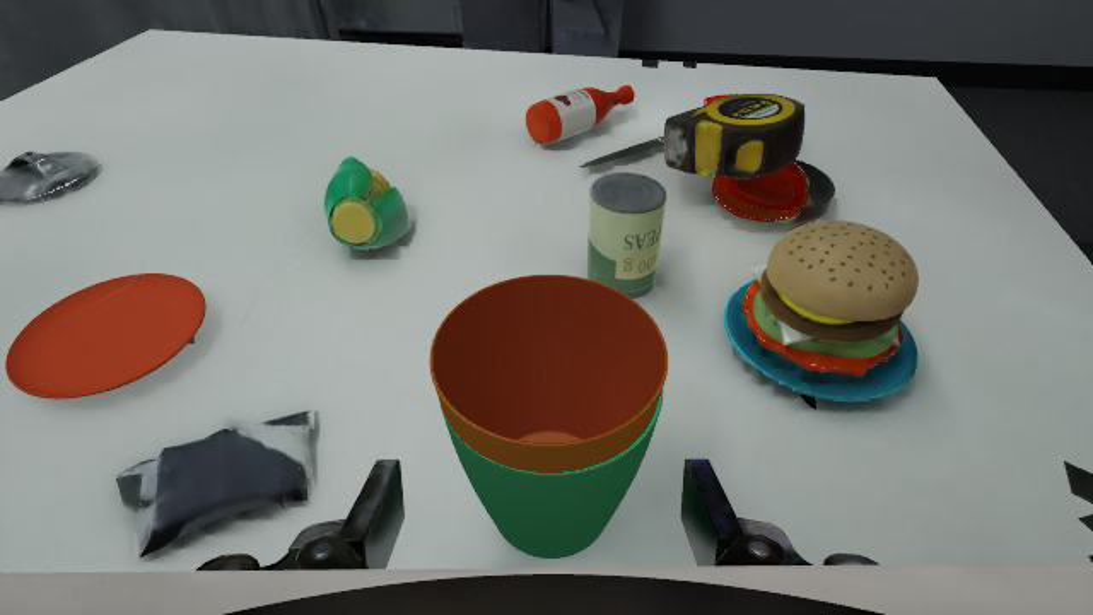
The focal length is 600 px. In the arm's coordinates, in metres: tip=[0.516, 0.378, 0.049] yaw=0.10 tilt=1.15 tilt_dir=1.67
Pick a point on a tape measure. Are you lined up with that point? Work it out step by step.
Tape measure: pixel (765, 134)
Going straight down, the gripper lands at: (542, 520)
Gap right in the image ≈ 0.144 m
Gap up in the image ≈ 0.252 m
Image right, in the arm's axes = (cos(yaw), sin(yaw)) = (cos(0.10), sin(0.10)) = (0.995, 0.100)
Image up, in the arm's axes = (-sin(yaw), cos(yaw)) = (-0.100, 0.995)
Move = gap right * image right + gap up * image up = 0.144 * (0.995, 0.100) + 0.252 * (-0.100, 0.995) = (0.118, 0.265) m
New position = tip + move = (0.516, 0.378) + (0.118, 0.265) = (0.634, 0.643) m
Distance to move = sqrt(0.118^2 + 0.265^2) = 0.290 m
Lined up (within 0.02 m)? 0.290 >= 0.02, so no
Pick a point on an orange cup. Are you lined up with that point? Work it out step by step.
Orange cup: pixel (576, 392)
Going straight down, the gripper lands at: (542, 520)
Gap right in the image ≈ 0.015 m
Gap up in the image ≈ 0.055 m
Image right, in the arm's axes = (cos(yaw), sin(yaw)) = (cos(0.10), sin(0.10)) = (0.995, 0.100)
Image up, in the arm's axes = (-sin(yaw), cos(yaw)) = (-0.100, 0.995)
Move = gap right * image right + gap up * image up = 0.015 * (0.995, 0.100) + 0.055 * (-0.100, 0.995) = (0.009, 0.056) m
New position = tip + move = (0.516, 0.378) + (0.009, 0.056) = (0.525, 0.434) m
Distance to move = sqrt(0.009^2 + 0.056^2) = 0.057 m
Lined up (within 0.02 m)? 0.057 >= 0.02, so no
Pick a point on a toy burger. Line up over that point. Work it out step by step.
Toy burger: pixel (861, 292)
Going straight down, the gripper lands at: (542, 520)
Gap right in the image ≈ 0.145 m
Gap up in the image ≈ 0.096 m
Image right, in the arm's axes = (cos(yaw), sin(yaw)) = (cos(0.10), sin(0.10)) = (0.995, 0.100)
Image up, in the arm's axes = (-sin(yaw), cos(yaw)) = (-0.100, 0.995)
Move = gap right * image right + gap up * image up = 0.145 * (0.995, 0.100) + 0.096 * (-0.100, 0.995) = (0.135, 0.110) m
New position = tip + move = (0.516, 0.378) + (0.135, 0.110) = (0.651, 0.488) m
Distance to move = sqrt(0.135^2 + 0.110^2) = 0.174 m
Lined up to begin with (within 0.02 m)? 0.174 >= 0.02, so no
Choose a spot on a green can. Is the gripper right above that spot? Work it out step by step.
Green can: pixel (629, 229)
Going straight down, the gripper lands at: (542, 520)
Gap right in the image ≈ 0.047 m
Gap up in the image ≈ 0.162 m
Image right, in the arm's axes = (cos(yaw), sin(yaw)) = (cos(0.10), sin(0.10)) = (0.995, 0.100)
Image up, in the arm's axes = (-sin(yaw), cos(yaw)) = (-0.100, 0.995)
Move = gap right * image right + gap up * image up = 0.047 * (0.995, 0.100) + 0.162 * (-0.100, 0.995) = (0.031, 0.166) m
New position = tip + move = (0.516, 0.378) + (0.031, 0.166) = (0.547, 0.544) m
Distance to move = sqrt(0.031^2 + 0.166^2) = 0.169 m
Lined up (within 0.02 m)? 0.169 >= 0.02, so no
